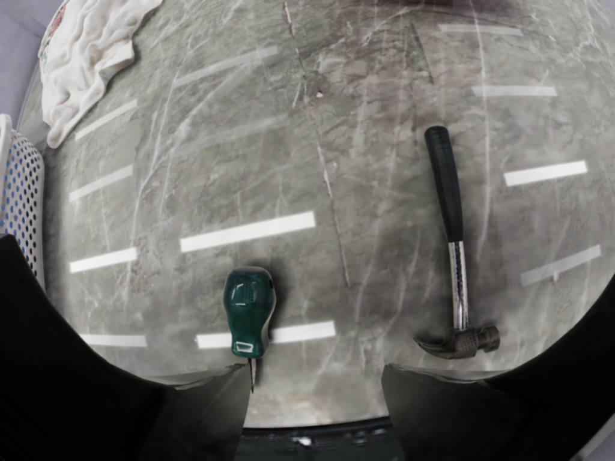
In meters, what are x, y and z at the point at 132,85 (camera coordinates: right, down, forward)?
(-0.196, -0.162, 0.241)

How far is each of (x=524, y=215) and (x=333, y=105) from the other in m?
0.175

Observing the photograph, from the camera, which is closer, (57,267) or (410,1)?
(410,1)

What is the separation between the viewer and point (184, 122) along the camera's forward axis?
22.2 cm

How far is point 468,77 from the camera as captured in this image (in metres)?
0.190

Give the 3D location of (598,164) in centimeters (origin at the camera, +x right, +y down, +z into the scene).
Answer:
(28.7, -6.5, 16.2)

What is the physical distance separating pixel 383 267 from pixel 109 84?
363 mm

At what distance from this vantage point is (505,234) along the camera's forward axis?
175 mm

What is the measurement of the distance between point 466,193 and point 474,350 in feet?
0.370

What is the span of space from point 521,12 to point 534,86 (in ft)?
0.406

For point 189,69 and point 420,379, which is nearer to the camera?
point 420,379

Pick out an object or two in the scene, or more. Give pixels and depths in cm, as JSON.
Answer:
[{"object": "white cloth", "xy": [97, 26], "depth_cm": 20.9}, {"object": "white basket", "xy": [3, 144], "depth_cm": 16.1}, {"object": "hammer", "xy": [457, 345], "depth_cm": 15.7}, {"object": "short green screwdriver", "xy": [241, 289], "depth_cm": 16.2}]

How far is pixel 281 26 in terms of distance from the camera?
0.220m

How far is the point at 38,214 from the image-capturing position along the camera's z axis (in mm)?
232

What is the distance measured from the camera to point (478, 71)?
18.9cm

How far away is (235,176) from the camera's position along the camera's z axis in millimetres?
208

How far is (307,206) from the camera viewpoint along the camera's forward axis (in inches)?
7.80

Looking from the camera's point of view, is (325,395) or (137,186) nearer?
(325,395)
